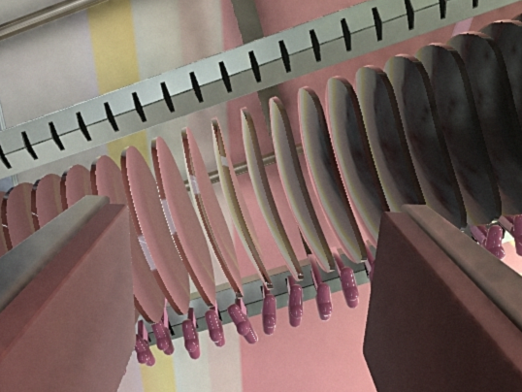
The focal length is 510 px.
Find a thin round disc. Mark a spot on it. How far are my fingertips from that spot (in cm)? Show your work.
Where the fingertips would meet: pixel (250, 281), depth ≈ 7.7 cm
Thin round disc: pixel (326, 191), depth ≈ 16.2 cm
Ahead = object depth − fingertip depth = 16.2 − 7.7 = 8.5 cm
Right of the fingertips ≈ 2.9 cm
Down from the fingertips ≈ -2.6 cm
Straight-line distance = √(ahead² + right² + down²) = √(8.5² + 2.9² + (-2.6)²) = 9.3 cm
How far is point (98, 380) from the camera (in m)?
0.060
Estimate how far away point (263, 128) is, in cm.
23.7
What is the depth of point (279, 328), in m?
0.280
